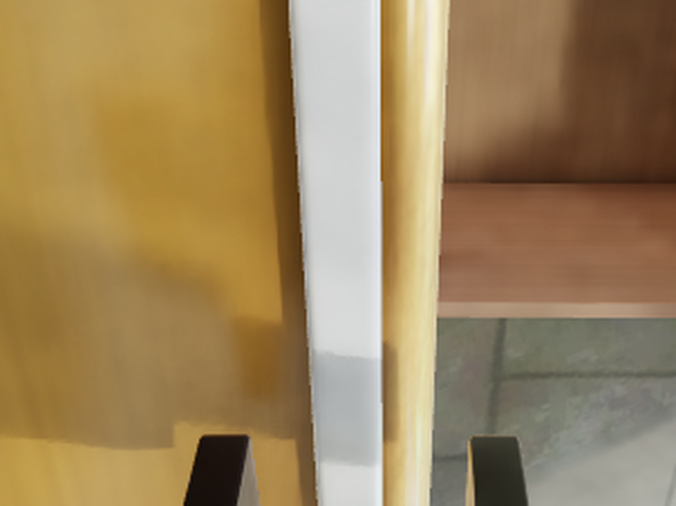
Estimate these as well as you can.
- Estimate the distance between the camera and the spot at (110, 233). A rough figure will do.
- 13 centimeters
- Estimate the distance between the camera and the spot at (48, 292). A rough figure will do.
- 14 centimeters
- Estimate the distance between the camera and the spot at (164, 204). A rough figure will do.
- 13 centimeters
